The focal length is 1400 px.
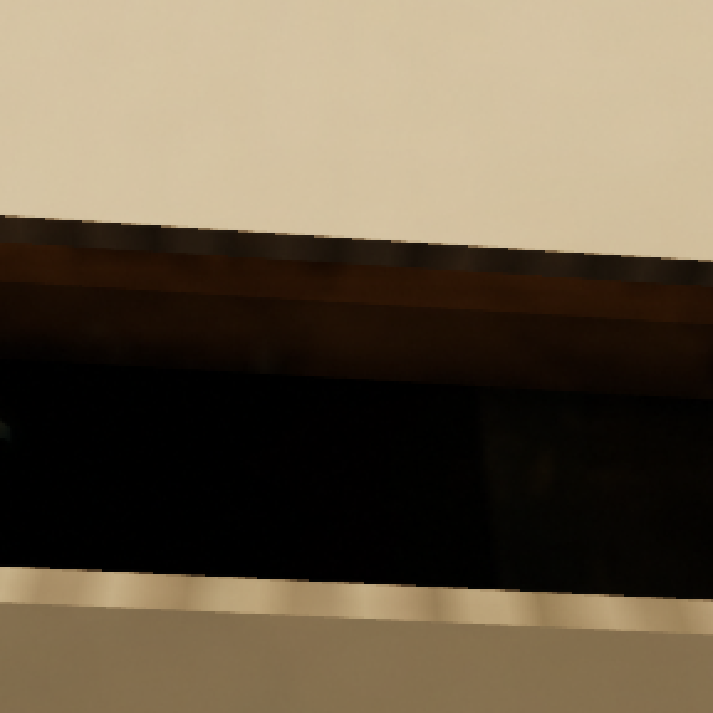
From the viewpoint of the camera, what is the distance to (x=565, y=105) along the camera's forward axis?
119 mm

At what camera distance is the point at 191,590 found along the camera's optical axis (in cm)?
7.8

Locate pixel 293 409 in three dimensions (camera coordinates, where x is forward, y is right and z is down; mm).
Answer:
(400, -18, 15)

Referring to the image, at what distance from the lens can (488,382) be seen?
15.77 inches

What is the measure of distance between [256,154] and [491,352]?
262mm

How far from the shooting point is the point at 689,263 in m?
0.11

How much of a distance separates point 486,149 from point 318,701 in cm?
5.2

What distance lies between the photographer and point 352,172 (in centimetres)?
11.3

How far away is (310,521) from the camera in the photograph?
0.39 meters

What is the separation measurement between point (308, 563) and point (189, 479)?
41 mm

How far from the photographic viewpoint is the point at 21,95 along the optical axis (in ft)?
0.38

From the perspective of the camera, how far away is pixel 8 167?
0.11m

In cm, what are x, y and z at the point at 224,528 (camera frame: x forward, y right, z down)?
(39.0, -3.7, 4.8)

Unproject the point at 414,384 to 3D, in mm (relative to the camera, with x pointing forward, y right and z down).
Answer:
(405, 17, 8)

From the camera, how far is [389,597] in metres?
0.08
